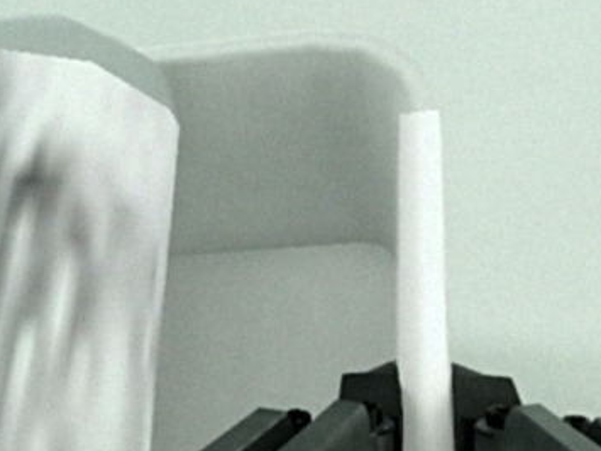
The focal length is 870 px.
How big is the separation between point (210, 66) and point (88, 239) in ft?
0.248

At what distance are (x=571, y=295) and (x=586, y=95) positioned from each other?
107 mm

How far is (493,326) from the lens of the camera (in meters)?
0.367

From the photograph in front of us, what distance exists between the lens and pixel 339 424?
0.462 feet

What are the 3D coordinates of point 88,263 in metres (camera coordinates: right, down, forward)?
(-0.045, 0.008, 0.195)

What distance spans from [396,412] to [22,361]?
7.2cm

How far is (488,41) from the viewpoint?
0.446 m

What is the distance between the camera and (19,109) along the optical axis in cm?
20.2

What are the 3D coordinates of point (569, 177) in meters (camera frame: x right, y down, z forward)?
(0.124, -0.022, 0.393)

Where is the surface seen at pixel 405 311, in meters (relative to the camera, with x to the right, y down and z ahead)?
(0.023, 0.019, 0.195)

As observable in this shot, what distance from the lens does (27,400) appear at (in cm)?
17.2

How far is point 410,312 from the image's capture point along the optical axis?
19.4 cm

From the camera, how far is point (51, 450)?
17.2cm

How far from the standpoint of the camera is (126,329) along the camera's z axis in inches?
7.71

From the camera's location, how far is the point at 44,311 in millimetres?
182
